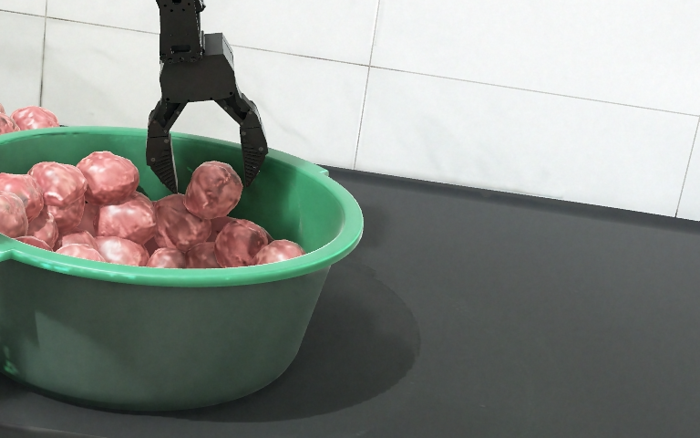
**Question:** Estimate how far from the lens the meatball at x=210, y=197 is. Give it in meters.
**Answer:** 1.62 m

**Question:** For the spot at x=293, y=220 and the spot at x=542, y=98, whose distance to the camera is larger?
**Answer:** the spot at x=542, y=98

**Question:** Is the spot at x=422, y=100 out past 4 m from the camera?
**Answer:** no

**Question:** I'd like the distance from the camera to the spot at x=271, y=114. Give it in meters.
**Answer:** 2.06 m

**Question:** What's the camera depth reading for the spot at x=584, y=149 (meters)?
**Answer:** 2.05 m

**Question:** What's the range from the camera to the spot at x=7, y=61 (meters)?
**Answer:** 2.06 m

